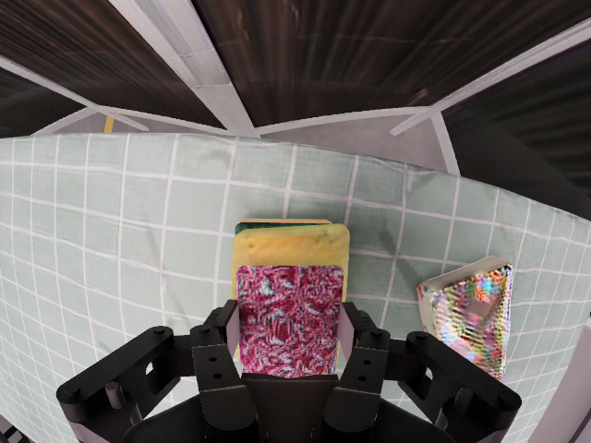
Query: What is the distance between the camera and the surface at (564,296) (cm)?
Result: 21.7 centimeters
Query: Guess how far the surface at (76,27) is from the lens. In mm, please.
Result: 174 millimeters
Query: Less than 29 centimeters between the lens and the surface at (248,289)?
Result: yes
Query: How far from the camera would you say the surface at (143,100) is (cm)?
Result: 48.0 centimeters
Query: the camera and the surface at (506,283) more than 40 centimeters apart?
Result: no
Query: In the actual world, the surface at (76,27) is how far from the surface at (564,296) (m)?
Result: 0.650 meters
